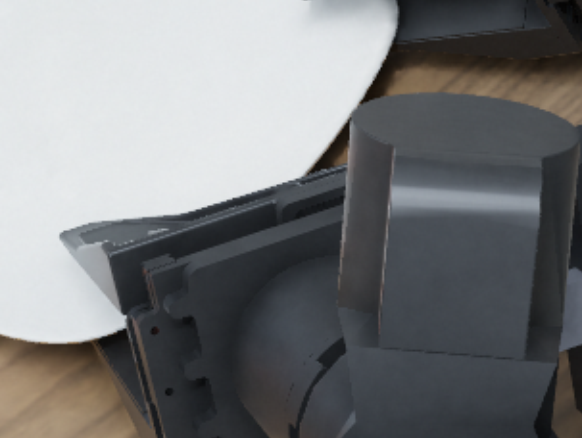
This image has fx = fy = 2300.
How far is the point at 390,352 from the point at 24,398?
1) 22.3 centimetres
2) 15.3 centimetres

1) 22.3 centimetres

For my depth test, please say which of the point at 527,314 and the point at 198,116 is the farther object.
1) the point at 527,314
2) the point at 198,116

2) the point at 198,116

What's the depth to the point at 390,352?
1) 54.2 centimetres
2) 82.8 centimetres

1) 54.2 centimetres

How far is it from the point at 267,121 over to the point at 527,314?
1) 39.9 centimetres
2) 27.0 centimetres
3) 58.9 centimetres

2) 27.0 centimetres

